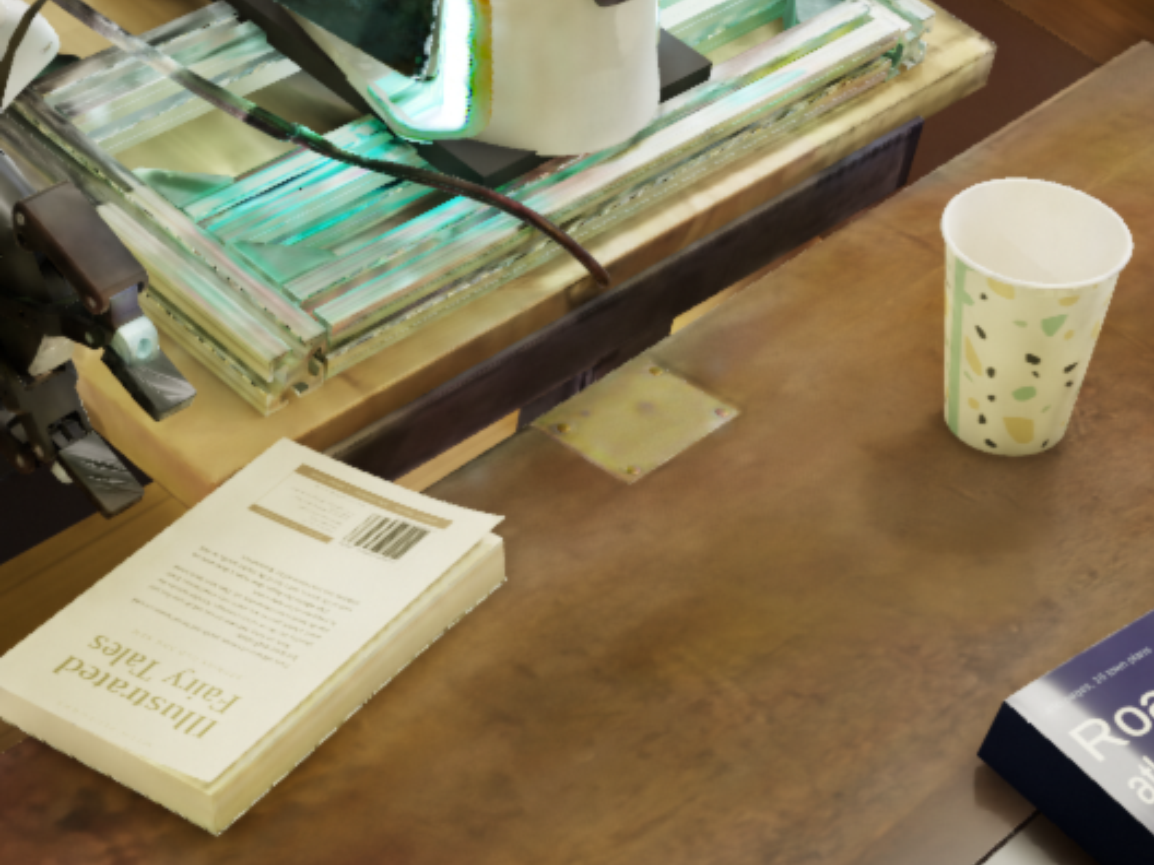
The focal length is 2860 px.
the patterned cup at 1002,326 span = 0.13m
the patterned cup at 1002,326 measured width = 0.07m
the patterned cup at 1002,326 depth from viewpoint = 1.32m
